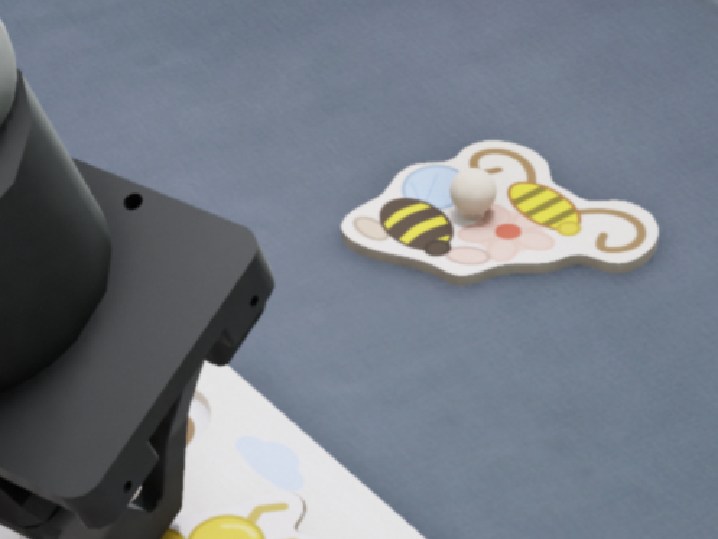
Q1. Which sits closer to the camera, pixel (166, 233) or pixel (246, 149), in this frame?
A1. pixel (166, 233)

Q2. At what distance from the camera does pixel (52, 151) appear? I need it in mm.
A2. 478 mm

Q3. Give the depth of pixel (634, 366) relative to the camera. I need it in mm.
A3. 649 mm

Q4. Out of pixel (311, 161) and pixel (57, 242), which one is the farther away?
A4. pixel (311, 161)

Q5. Does the gap between the lens and pixel (663, 307) exceed 1600 mm? (yes/no)
A5. no

Q6. So how far is pixel (166, 233) from pixel (246, 149)? I need it in mm.
A6. 227 mm

